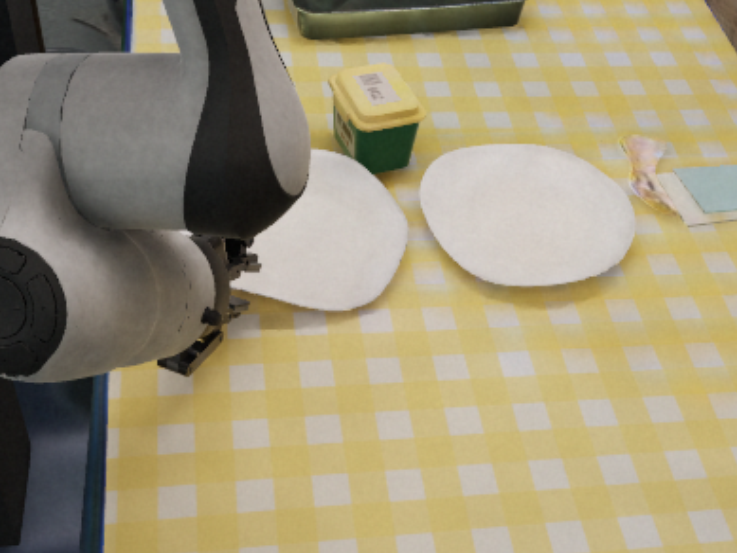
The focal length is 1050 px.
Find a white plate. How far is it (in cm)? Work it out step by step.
Position in the image: (542, 216)
Endpoints: (424, 214), (634, 214)
Size in the image = 634 - 424 = 210 px
Actual size ≈ 20.0 cm
Depth = focal length × actual size / size in the image = 1050 × 20.0 / 210 = 100.0 cm
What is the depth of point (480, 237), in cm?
96.7
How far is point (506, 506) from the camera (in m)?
0.773
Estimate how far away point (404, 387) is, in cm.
83.9
